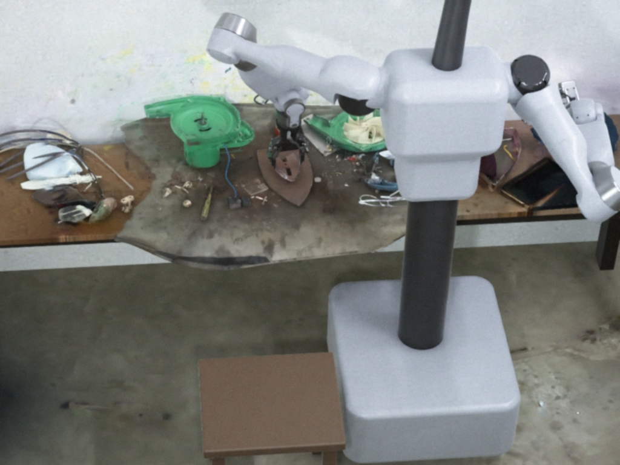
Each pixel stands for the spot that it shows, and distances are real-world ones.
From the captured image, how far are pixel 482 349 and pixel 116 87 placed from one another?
1271 millimetres

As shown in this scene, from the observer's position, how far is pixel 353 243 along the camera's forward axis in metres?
4.274

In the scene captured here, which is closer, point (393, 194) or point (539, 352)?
point (393, 194)

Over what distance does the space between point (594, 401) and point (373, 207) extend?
889mm

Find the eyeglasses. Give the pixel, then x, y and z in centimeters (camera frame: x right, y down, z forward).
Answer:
(399, 199), at (24.5, -9.0, 433.0)

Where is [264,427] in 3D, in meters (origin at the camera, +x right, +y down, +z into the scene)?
(-0.116, 0.494, 4.010)

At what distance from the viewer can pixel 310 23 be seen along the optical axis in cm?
441.4

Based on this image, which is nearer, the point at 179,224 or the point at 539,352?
the point at 179,224

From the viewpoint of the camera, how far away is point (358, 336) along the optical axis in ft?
14.375

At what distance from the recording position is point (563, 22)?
14.736 ft

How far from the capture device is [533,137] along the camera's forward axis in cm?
458.5

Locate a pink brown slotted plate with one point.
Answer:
(291, 164)

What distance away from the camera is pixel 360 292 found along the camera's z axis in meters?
4.511

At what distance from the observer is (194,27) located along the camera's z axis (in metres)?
4.387

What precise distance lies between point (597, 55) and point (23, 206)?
1.696m

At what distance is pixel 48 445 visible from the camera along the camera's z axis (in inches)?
173.99

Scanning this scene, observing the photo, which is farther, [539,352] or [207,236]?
[539,352]

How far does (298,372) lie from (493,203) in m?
0.730

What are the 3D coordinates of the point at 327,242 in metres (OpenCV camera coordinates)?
(0.048, 0.027, 4.271)
